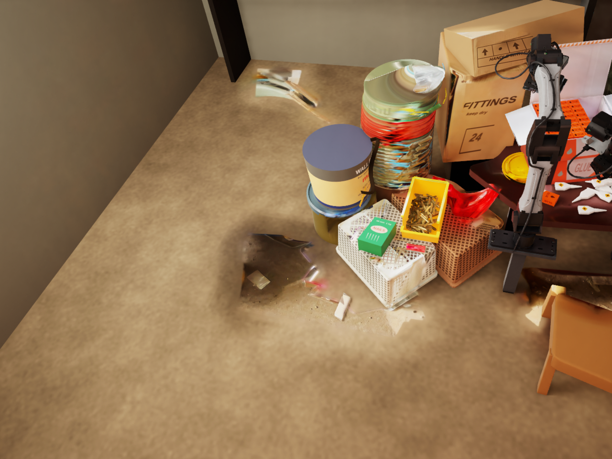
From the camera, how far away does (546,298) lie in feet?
5.80

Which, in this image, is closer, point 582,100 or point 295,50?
point 582,100

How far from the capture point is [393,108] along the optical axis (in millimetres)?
1754

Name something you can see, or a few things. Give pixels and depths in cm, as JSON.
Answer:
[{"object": "white upturned basket", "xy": [417, 267], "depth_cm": 186.3}, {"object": "orange-brown stool", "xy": [572, 322], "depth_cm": 159.5}, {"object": "paint pail", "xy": [344, 183], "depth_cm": 188.4}, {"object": "green nail box", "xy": [374, 242], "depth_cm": 183.8}, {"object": "red plastic bag", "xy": [476, 202], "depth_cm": 189.1}]

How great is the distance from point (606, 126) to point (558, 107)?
0.20 meters

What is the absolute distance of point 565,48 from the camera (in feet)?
5.58

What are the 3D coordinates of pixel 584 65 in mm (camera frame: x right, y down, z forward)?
(947, -559, 1737)

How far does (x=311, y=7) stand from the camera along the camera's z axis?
109.62 inches

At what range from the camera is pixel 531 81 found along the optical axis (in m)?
1.63

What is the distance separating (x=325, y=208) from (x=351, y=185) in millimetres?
194

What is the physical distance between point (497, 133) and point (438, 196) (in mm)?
333

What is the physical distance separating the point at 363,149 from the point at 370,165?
6.4cm

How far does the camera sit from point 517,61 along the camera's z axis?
69.00 inches

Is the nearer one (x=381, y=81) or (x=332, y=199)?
(x=381, y=81)

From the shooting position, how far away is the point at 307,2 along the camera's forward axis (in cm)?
276.9

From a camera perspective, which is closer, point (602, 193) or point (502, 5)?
point (602, 193)

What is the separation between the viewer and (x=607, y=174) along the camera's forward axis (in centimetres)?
155.9

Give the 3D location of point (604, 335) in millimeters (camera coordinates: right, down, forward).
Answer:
(908, 322, 1553)
